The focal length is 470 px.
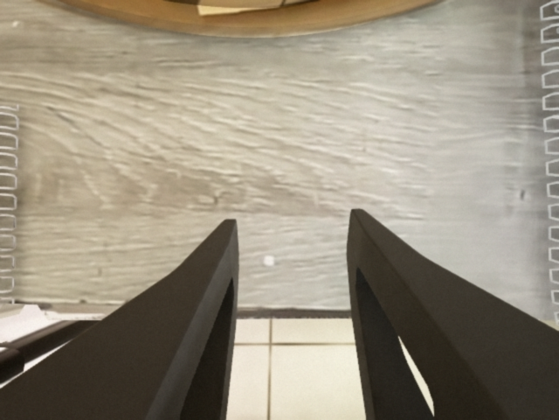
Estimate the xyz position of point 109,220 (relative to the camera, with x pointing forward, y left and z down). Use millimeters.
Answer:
(202, 72, 5)

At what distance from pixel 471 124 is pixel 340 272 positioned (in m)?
0.085

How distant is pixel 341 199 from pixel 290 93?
51mm

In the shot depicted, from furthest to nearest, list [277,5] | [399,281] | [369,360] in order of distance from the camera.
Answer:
[277,5] → [369,360] → [399,281]

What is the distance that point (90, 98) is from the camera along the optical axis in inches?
8.12

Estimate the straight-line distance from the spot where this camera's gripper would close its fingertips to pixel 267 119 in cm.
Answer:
9.8

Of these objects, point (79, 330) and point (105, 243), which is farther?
point (79, 330)

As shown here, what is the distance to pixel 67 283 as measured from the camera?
200 mm

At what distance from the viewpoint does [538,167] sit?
0.667ft

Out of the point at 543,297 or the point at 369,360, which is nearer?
the point at 369,360

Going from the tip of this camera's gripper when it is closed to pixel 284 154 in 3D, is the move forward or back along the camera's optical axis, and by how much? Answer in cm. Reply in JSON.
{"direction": "forward", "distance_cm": 8.5}

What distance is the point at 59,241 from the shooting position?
0.201m

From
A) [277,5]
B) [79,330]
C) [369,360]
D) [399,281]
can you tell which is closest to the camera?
[399,281]

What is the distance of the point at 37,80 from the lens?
0.207 m

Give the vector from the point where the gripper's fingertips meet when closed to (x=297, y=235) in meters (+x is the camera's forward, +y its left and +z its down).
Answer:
(0.082, -0.004, 0.005)

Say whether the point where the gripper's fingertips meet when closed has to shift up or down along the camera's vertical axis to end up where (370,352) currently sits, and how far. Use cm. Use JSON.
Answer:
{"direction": "down", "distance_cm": 2.3}

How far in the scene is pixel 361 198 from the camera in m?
0.202

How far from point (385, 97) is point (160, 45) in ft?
0.331

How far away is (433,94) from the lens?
20.6 centimetres

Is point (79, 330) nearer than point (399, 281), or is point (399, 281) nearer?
point (399, 281)

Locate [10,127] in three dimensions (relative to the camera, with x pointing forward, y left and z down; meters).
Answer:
(0.199, 0.113, -0.035)

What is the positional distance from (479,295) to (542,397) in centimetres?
2.3

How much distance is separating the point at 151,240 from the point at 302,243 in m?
0.064

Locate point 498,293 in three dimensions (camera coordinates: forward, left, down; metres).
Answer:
(0.199, -0.092, 0.035)

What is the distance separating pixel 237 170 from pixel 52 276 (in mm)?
89

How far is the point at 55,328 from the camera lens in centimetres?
50.9

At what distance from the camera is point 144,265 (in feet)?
0.657
